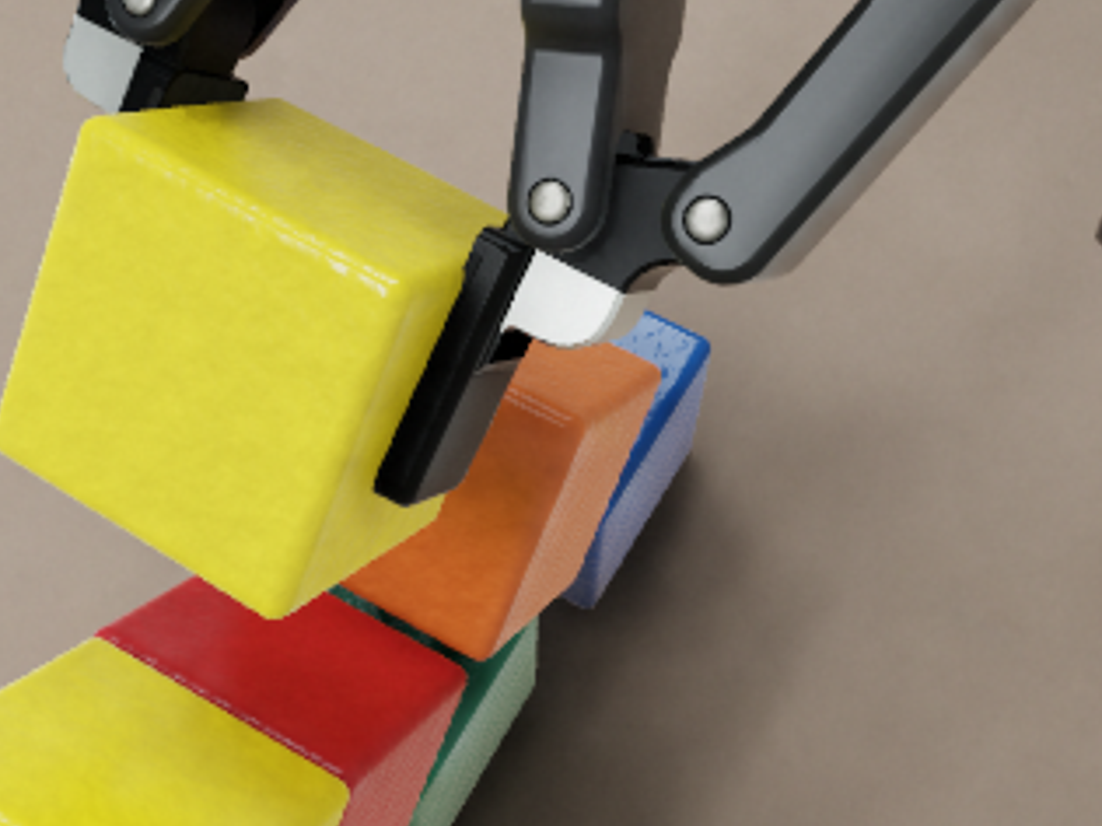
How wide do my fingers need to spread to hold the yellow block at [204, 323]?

0.050 m

